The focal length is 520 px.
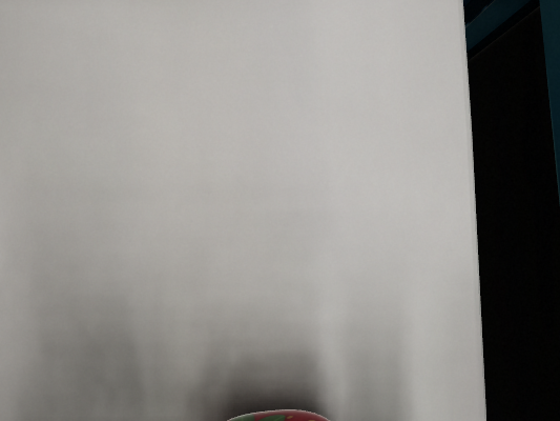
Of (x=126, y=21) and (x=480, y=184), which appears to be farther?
(x=480, y=184)

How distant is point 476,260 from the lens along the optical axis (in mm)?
176

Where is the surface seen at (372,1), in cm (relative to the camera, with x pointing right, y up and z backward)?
(3.1, 7.1, -17.6)

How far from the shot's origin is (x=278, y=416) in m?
0.157

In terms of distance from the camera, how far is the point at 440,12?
17.6 centimetres

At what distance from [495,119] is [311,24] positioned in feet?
0.533

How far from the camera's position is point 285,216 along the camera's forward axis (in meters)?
0.173

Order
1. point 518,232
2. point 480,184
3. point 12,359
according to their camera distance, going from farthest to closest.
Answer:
point 480,184, point 518,232, point 12,359

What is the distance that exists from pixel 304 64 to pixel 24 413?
0.486 feet

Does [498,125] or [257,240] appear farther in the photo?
[498,125]

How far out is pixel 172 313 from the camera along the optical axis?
0.562 ft

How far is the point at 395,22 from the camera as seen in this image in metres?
0.176

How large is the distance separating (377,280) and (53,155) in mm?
116

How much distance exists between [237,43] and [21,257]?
0.332 feet

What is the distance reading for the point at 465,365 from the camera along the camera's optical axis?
175 millimetres

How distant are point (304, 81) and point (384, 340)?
0.091 meters

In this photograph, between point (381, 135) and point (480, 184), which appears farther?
point (480, 184)

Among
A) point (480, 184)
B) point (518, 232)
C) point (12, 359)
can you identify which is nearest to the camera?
point (12, 359)

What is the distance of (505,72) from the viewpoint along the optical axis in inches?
10.89

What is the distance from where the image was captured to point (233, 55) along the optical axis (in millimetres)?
173

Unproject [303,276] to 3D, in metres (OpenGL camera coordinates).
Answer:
(0.008, -0.022, -0.173)

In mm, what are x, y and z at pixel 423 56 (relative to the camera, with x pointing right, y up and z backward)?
(49, 52, -176)

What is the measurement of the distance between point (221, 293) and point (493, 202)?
0.651 ft
